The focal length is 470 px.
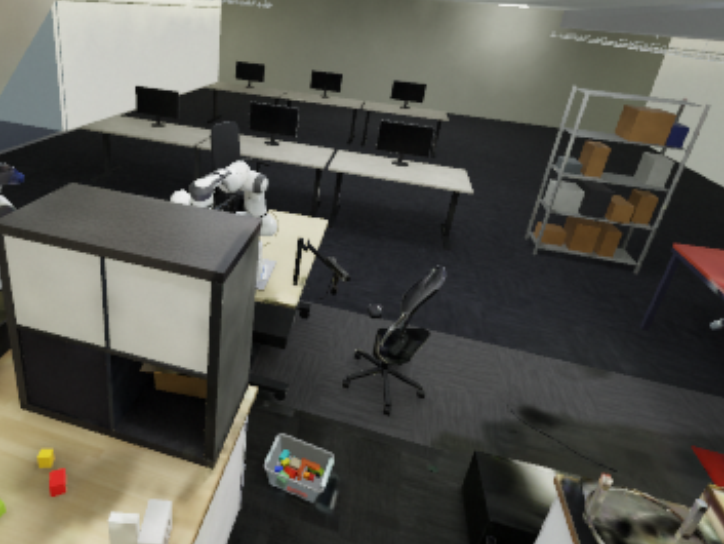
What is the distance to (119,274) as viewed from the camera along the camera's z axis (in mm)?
1291

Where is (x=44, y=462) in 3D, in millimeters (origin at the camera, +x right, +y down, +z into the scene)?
(-1054, 613, 1469)

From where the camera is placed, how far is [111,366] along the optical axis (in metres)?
1.472

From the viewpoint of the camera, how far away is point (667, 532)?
1865 millimetres

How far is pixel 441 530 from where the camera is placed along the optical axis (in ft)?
8.692

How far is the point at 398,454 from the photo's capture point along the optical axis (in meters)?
2.963

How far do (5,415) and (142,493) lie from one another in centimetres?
62.4

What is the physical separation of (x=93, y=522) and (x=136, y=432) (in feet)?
0.949

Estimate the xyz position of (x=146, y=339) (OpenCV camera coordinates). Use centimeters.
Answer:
(-68.8, 20.3, 140.2)

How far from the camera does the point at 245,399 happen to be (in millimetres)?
1914

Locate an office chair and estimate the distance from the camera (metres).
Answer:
[388, 341], 3.014 metres

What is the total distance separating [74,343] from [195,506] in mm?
637

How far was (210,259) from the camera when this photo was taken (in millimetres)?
1295

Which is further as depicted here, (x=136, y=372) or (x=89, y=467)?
(x=136, y=372)

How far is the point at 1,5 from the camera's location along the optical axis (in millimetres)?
1065

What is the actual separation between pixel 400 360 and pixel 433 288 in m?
0.494
